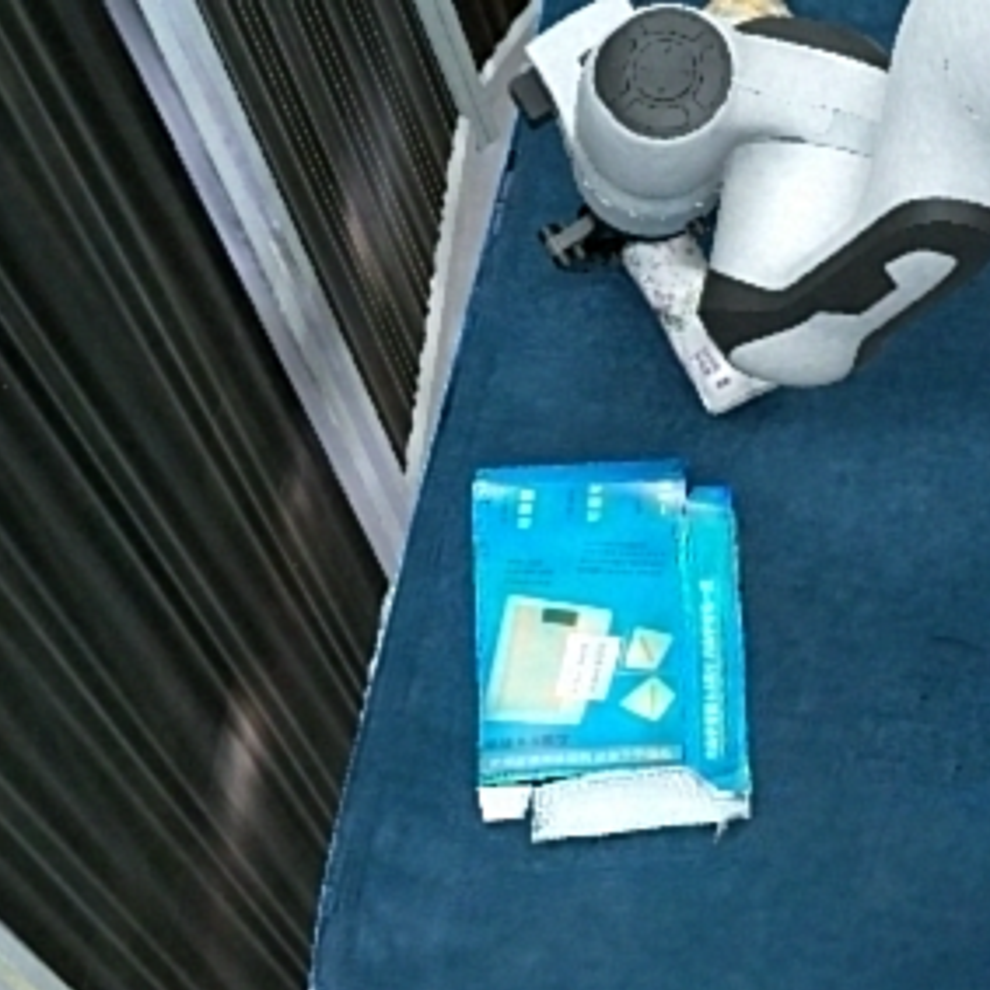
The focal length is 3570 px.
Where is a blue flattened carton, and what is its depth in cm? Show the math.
Pixel: (631, 606)
Edge pixels: (479, 656), (741, 649)
Apparent size = √((741 − 479)² + (656 − 649)²) = 262 px
Physical size ≈ 15.5 cm
Distance from the camera = focal length × physical size ÷ apparent size = 3570 × 15.5 ÷ 262 = 211.2 cm
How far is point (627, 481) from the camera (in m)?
2.121
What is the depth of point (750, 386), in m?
2.113
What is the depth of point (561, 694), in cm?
209.0
